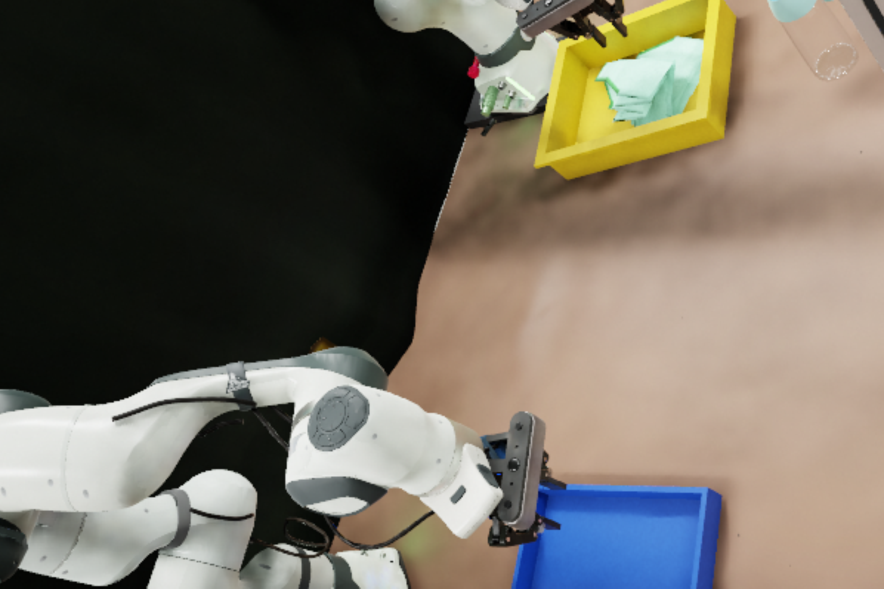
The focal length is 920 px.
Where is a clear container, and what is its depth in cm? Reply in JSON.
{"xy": [838, 58], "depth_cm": 137.8}
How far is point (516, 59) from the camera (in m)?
1.772
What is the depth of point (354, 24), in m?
1.772
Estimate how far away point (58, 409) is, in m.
0.963
